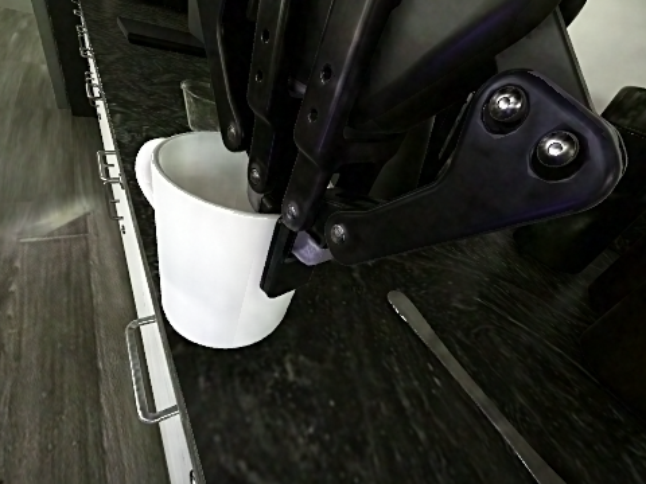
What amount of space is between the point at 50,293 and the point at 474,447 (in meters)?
1.44

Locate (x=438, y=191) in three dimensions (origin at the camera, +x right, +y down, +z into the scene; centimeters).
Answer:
(2.2, -1.0, 5.7)

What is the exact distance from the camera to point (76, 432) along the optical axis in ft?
2.72

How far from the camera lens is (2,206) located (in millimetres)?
1395

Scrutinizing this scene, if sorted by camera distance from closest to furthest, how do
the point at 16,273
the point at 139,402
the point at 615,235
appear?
the point at 139,402, the point at 615,235, the point at 16,273

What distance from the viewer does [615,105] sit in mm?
292

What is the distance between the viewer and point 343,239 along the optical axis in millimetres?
78

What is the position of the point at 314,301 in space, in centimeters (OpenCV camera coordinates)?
(-0.6, 4.3, 21.8)

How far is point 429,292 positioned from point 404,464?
14.1 centimetres

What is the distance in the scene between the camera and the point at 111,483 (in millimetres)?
767

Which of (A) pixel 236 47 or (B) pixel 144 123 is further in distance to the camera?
(B) pixel 144 123

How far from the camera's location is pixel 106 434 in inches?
33.09

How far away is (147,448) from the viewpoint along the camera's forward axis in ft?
2.75

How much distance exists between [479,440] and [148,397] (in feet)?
3.46

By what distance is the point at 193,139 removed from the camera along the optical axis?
136 mm

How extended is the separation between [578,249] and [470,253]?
0.396 feet

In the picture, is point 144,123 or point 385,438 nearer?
point 385,438
